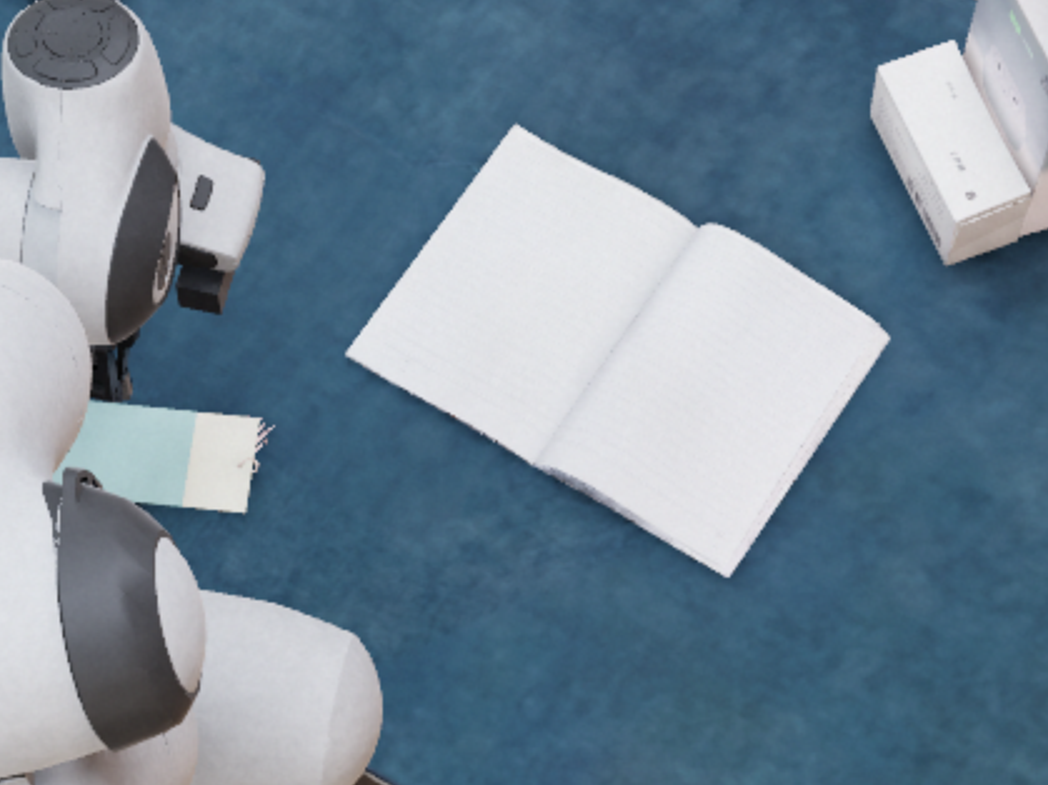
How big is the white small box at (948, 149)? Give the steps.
Real span ≈ 14.2 cm
Endpoints: (903, 58), (996, 247)
Span in the image = sqrt((996 - 903)^2 + (247 - 58)^2) = 211 px
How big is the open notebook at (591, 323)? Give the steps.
Real span ≈ 29.7 cm
Endpoints: (435, 232), (812, 452)
Span in the image = sqrt((812 - 435)^2 + (452 - 232)^2) = 436 px
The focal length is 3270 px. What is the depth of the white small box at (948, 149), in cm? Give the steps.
Distance from the camera = focal length * real span / span in the image = 3270 * 14.2 / 211 = 220.1 cm
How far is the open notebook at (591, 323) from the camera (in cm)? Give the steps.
Distance from the camera = focal length * real span / span in the image = 3270 * 29.7 / 436 = 222.8 cm
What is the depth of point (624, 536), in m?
2.125
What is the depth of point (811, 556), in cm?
212.0
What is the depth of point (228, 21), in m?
2.294
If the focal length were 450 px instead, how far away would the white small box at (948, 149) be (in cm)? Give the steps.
Distance from the camera = focal length * real span / span in the image = 450 * 14.2 / 211 = 30.3 cm
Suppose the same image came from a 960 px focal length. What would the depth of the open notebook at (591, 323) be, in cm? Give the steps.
Distance from the camera = focal length * real span / span in the image = 960 * 29.7 / 436 = 65.4 cm
